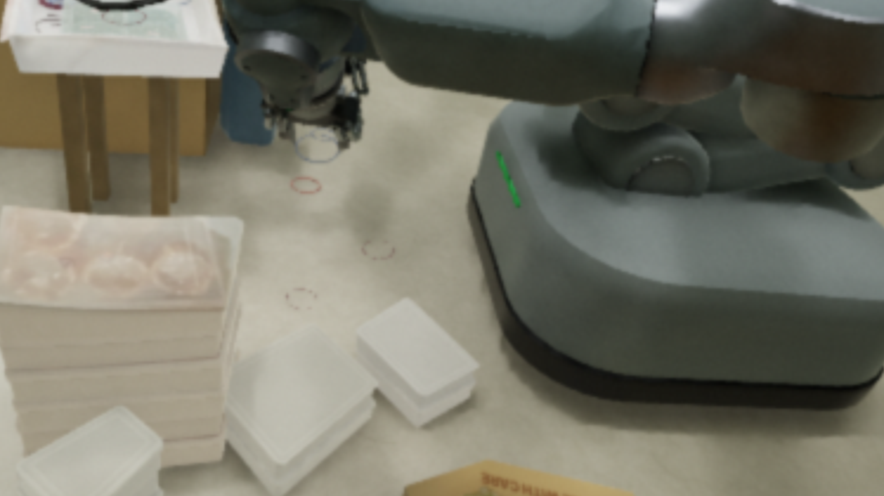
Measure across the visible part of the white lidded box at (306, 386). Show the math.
Actual size ≈ 17.6 cm
Edge pixels: (236, 449), (345, 352)
Size in the image = √((345 - 236)² + (449 - 352)²) = 146 px
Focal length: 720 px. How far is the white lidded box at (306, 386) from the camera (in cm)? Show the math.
Depth = focal length × actual size / size in the image = 720 × 17.6 / 146 = 86.8 cm
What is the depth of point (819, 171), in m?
1.056
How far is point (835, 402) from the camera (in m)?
1.026
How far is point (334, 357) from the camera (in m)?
0.921
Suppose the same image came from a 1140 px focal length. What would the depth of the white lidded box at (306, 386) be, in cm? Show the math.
Depth = focal length × actual size / size in the image = 1140 × 17.6 / 146 = 137.4 cm
